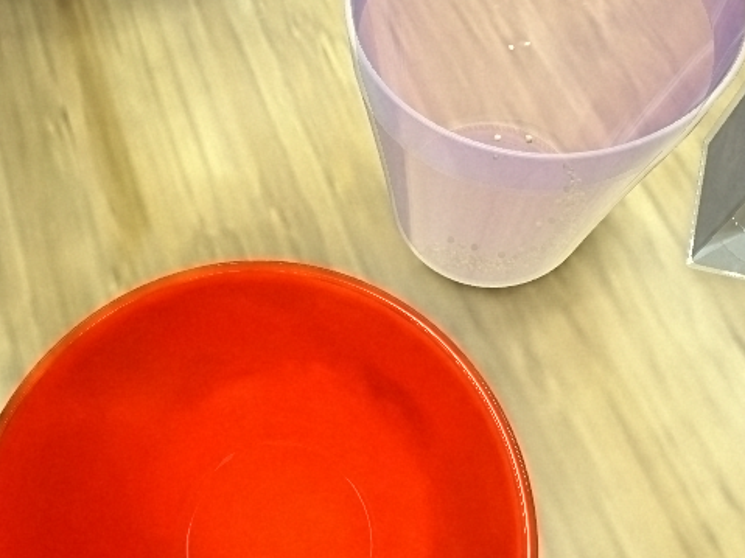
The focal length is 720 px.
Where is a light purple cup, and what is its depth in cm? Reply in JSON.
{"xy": [500, 16], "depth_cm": 18.5}
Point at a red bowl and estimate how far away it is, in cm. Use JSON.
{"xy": [311, 448], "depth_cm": 19.0}
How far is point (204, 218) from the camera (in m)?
0.220
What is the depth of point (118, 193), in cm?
22.5
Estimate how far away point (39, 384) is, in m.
0.150
